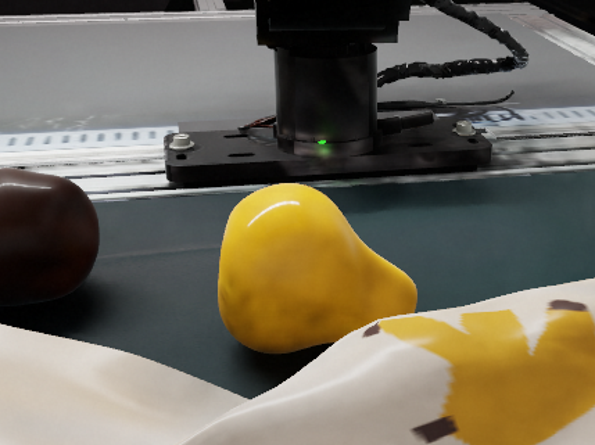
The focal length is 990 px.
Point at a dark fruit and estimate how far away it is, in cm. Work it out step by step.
Location: (7, 236)
Endpoints: (31, 170), (31, 303)
Size in pixels = 303 - 170 = 133 px
True size ~ 5.6 cm
Distance = focal length * true size / size in pixels = 990 * 5.6 / 133 = 41.7 cm
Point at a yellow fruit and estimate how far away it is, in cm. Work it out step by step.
Location: (283, 286)
Endpoints: (217, 295), (363, 241)
Size in pixels = sqrt((363 - 217)**2 + (295 - 241)**2) = 156 px
True size ~ 6.0 cm
Distance = focal length * true size / size in pixels = 990 * 6.0 / 156 = 38.1 cm
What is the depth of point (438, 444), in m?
0.204
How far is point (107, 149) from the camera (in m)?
0.633
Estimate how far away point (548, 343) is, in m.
0.221
